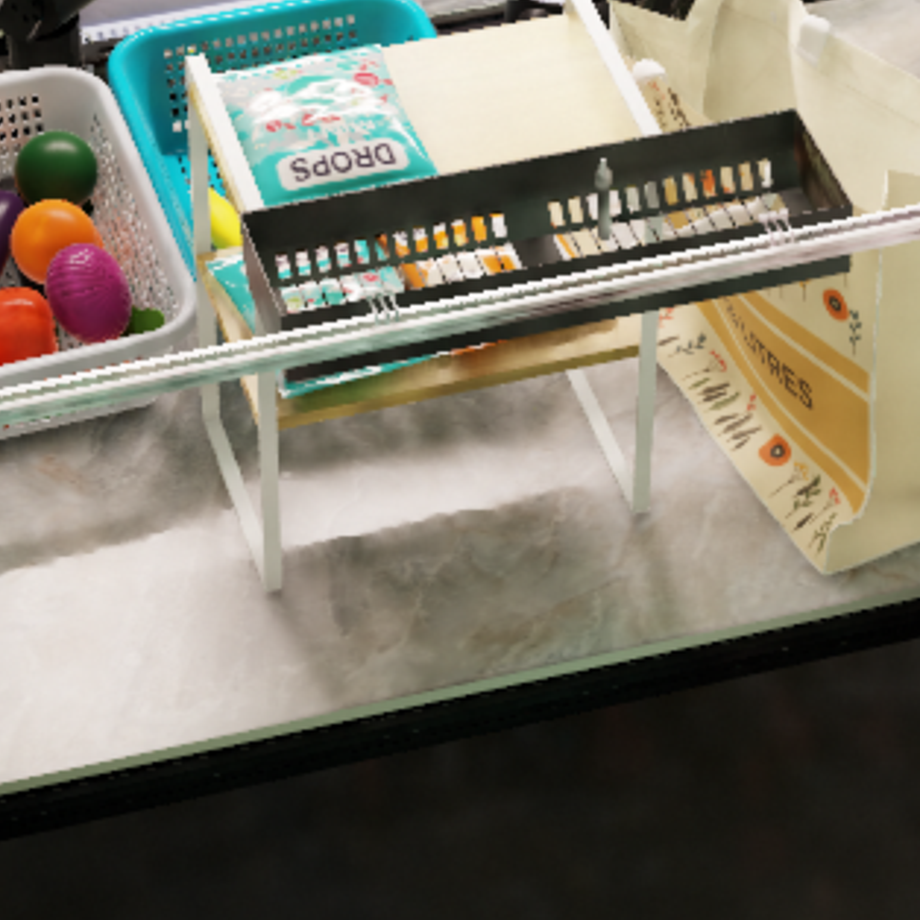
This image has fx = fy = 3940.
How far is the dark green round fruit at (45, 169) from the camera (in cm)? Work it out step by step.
Physical span ≈ 6.8 cm
Edges: (14, 169), (99, 169)
Span in the image = 99 − 14 = 85 px
Distance = focal length × physical span / span in the image = 3940 × 6.8 / 85 = 315.2 cm
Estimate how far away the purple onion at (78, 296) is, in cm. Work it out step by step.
Physical span ≈ 6.2 cm
Edges: (50, 306), (125, 281)
Span in the image = √((125 − 50)² + (306 − 281)²) = 79 px
Distance = focal length × physical span / span in the image = 3940 × 6.2 / 79 = 309.2 cm
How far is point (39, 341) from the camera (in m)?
3.02
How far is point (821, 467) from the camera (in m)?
2.95
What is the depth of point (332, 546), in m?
2.94
